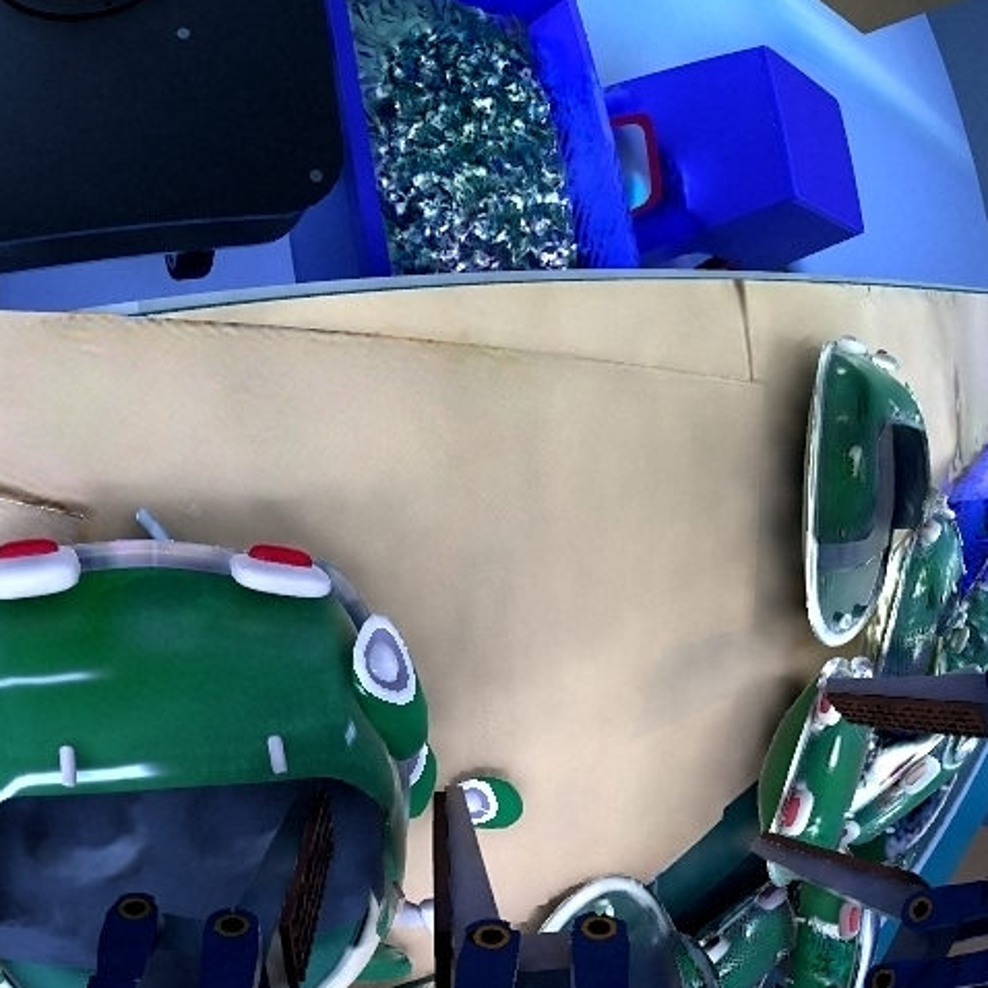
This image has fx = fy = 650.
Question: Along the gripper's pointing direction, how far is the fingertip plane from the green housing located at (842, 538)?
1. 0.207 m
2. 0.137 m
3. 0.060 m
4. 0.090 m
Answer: 2. 0.137 m

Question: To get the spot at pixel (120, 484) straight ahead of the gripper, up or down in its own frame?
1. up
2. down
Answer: 1. up

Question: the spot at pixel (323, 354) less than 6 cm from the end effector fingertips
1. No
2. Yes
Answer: 1. No

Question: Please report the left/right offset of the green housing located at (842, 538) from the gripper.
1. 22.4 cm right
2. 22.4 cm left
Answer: 1. 22.4 cm right

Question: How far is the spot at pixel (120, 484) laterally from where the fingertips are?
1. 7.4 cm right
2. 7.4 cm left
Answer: 2. 7.4 cm left

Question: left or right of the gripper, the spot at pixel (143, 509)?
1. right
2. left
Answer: 2. left

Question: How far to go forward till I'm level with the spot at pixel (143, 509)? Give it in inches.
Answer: 0.9 in.

